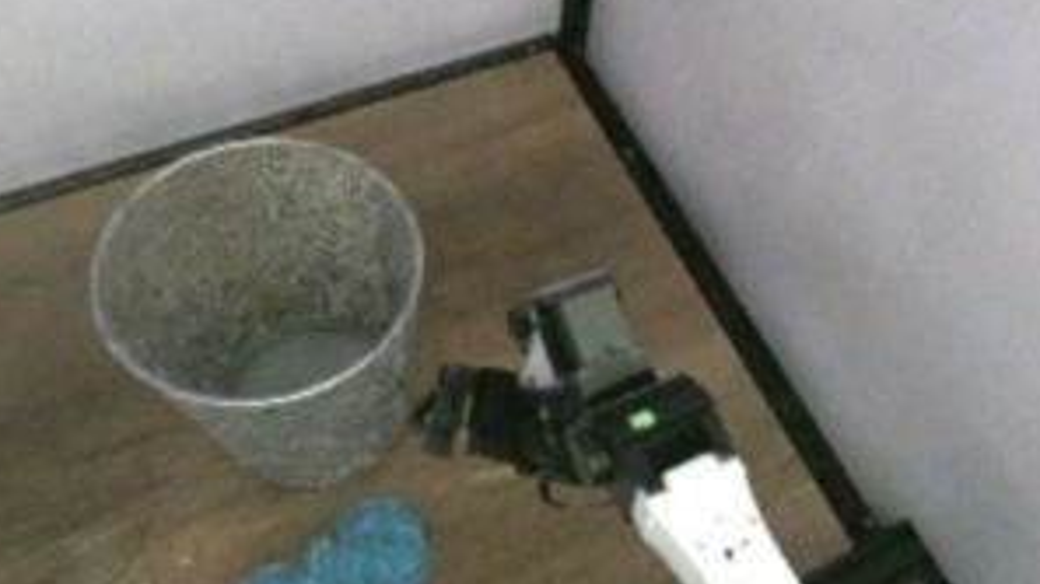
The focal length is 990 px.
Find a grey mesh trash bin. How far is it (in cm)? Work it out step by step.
Location: (355, 372)
Opposite edges: (183, 412), (381, 174)
Span in pixels = sqrt((381 - 183)**2 + (412 - 174)**2) = 310 px
True span ~ 23.5 cm
Depth = focal length * true span / span in pixels = 990 * 23.5 / 310 = 75.0 cm
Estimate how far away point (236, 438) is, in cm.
79.1
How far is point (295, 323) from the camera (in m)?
1.010
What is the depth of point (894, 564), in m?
0.989
